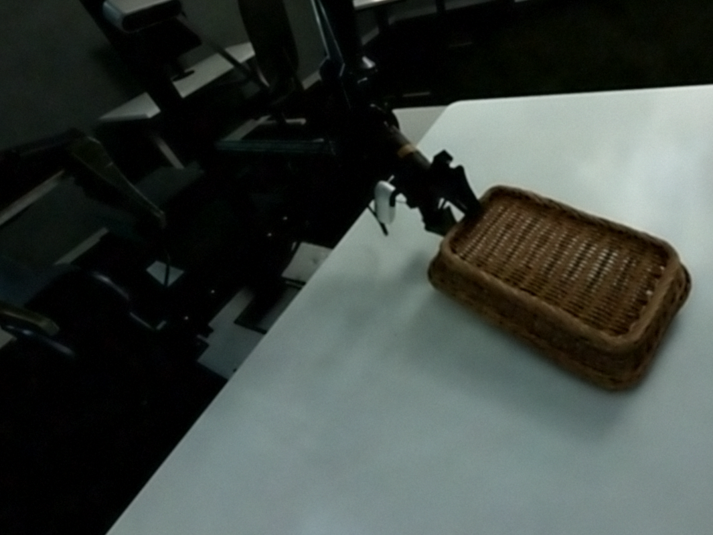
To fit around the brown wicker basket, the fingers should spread 18.3 centimetres.
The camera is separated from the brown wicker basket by 35.4 centimetres.
